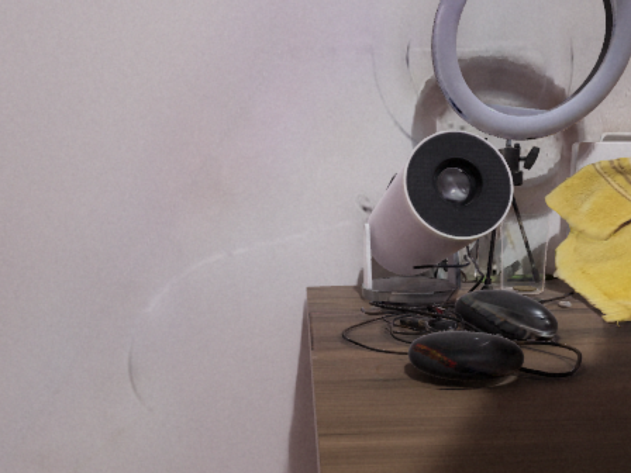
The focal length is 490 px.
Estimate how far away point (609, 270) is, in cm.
53.2
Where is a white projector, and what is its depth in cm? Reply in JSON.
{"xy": [457, 171], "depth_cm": 43.1}
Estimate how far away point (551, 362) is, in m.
0.342
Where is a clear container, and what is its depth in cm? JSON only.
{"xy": [527, 237], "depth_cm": 55.1}
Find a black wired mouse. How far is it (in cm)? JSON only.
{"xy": [500, 308], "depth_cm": 39.2}
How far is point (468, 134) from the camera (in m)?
0.431
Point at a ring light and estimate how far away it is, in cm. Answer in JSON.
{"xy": [488, 118], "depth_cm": 56.0}
